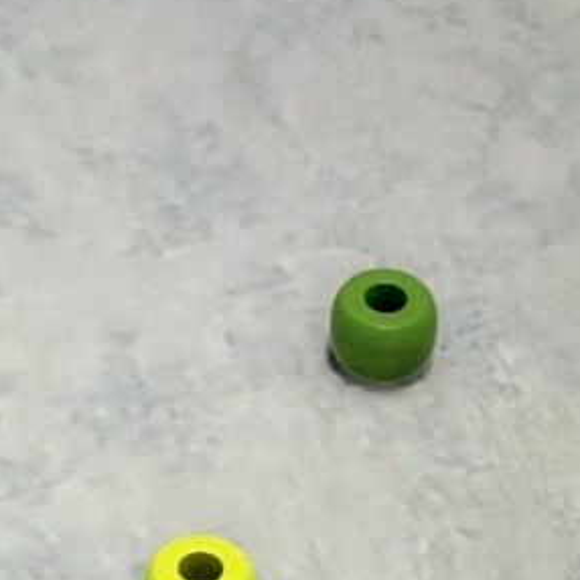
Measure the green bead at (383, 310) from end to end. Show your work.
Real span ≈ 3.1 cm
Edge pixels: (383, 268), (383, 382)
Span in pixels = 382 − 268 = 114 px
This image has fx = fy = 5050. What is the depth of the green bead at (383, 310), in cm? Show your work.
Depth = focal length × real span ÷ span in pixels = 5050 × 3.1 ÷ 114 = 137.3 cm
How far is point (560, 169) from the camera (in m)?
1.396
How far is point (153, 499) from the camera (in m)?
1.299
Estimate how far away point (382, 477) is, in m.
1.306
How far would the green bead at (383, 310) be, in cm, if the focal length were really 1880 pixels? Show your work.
Depth = focal length × real span ÷ span in pixels = 1880 × 3.1 ÷ 114 = 51.1 cm
